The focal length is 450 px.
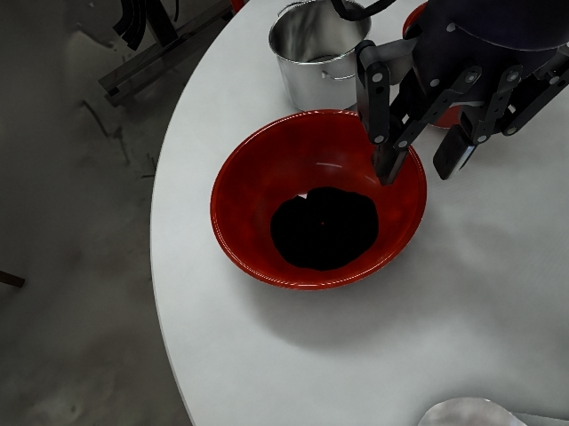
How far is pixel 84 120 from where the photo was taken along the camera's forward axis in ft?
5.660

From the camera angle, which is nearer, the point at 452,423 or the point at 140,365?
the point at 452,423

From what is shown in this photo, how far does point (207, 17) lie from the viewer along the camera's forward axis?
181.8 cm

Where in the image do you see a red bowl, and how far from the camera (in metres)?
[288, 190], 0.401 metres

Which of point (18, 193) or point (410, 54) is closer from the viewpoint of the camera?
point (410, 54)

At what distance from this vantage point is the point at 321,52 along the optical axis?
0.496 m

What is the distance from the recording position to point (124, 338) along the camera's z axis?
1205mm

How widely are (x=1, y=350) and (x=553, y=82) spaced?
1.449 metres

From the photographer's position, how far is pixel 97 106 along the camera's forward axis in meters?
1.752

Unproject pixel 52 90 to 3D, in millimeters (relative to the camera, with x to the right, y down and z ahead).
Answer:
(-953, -503, 1867)

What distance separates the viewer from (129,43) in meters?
1.500

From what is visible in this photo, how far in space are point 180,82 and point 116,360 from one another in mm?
1043

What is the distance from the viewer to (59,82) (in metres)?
1.888

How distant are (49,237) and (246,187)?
4.222 feet

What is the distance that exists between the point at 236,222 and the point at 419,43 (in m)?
0.197

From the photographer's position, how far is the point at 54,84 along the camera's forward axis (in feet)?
6.193

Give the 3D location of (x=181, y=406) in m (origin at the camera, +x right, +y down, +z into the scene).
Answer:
(-0.244, 0.462, 1.080)

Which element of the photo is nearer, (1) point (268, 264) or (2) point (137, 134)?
(1) point (268, 264)
